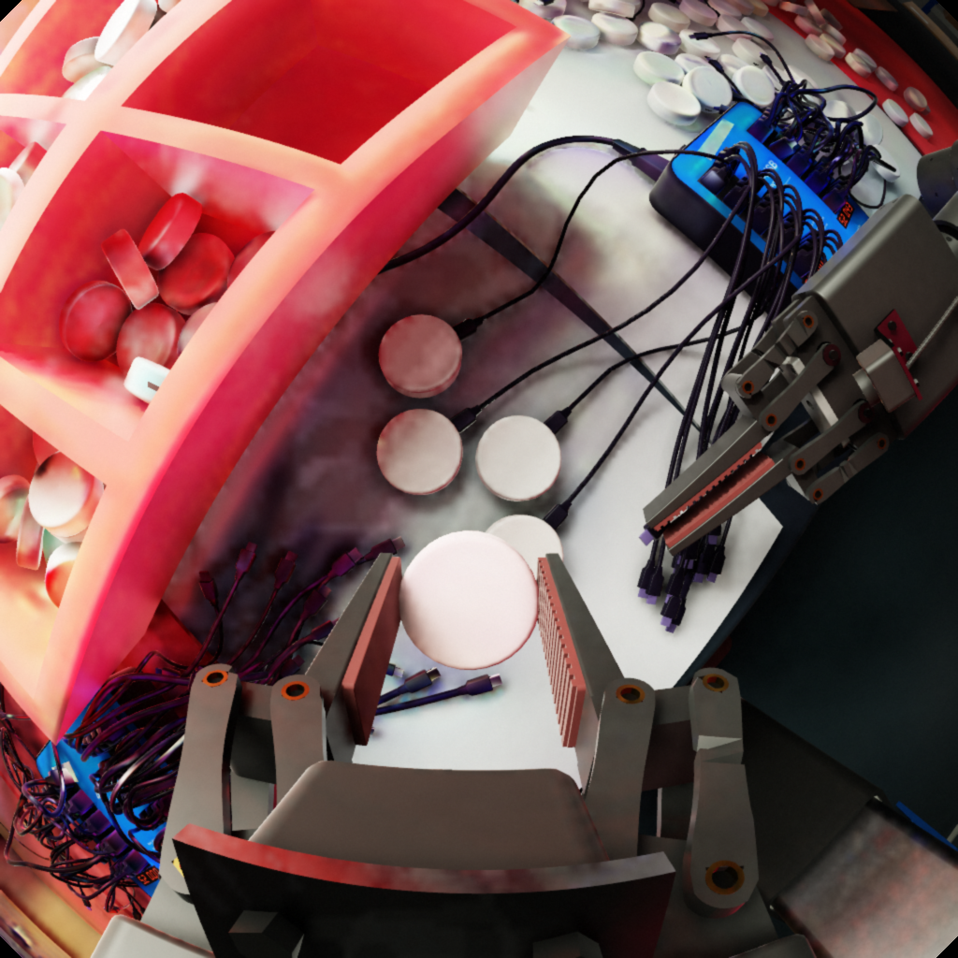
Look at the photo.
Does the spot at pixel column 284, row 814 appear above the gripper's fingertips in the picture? no
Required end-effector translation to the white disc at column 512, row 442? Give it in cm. 2cm right, 3cm up, 11cm forward
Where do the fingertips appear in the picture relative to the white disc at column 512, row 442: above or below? below
